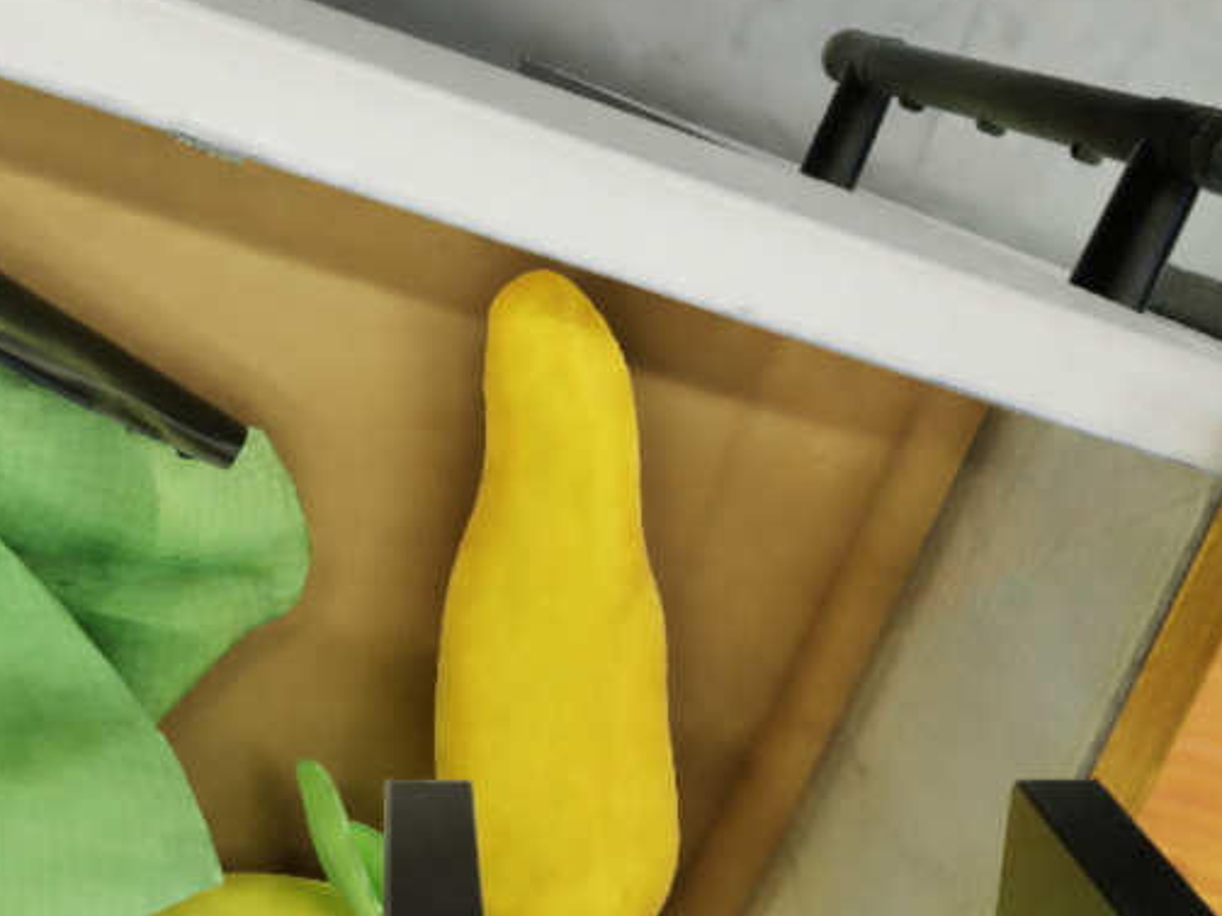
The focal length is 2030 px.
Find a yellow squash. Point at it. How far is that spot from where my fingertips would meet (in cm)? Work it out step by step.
Where the fingertips would meet: pixel (729, 865), depth ≈ 17.1 cm
Yellow squash: pixel (572, 606), depth ≈ 27.6 cm
Forward = object depth - fingertip depth = 27.6 - 17.1 = 10.5 cm
Right of the fingertips ≈ -0.4 cm
Down from the fingertips ≈ -2.9 cm
Straight-line distance = √(forward² + right² + down²) = √(10.5² + (-0.4)² + (-2.9)²) = 10.9 cm
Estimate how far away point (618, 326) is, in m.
0.29
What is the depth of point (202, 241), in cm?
28.1
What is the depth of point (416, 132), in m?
0.21
